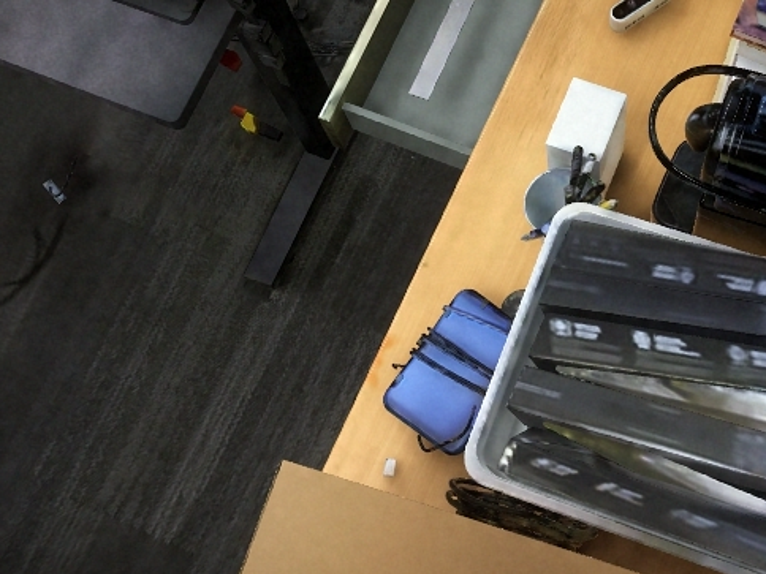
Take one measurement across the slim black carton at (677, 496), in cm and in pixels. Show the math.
True size ≈ 5.6 cm
Edges: (666, 532), (686, 468)
Size in pixels = √((686 - 666)² + (532 - 468)²) = 67 px
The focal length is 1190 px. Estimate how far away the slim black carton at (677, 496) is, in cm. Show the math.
Distance = focal length × true size / size in pixels = 1190 × 5.6 / 67 = 99.5 cm
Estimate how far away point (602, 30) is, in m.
1.265
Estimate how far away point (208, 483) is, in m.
2.148
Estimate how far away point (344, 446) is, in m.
1.165
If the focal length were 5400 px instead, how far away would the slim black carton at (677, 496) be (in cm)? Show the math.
Distance = focal length × true size / size in pixels = 5400 × 5.6 / 67 = 451.3 cm
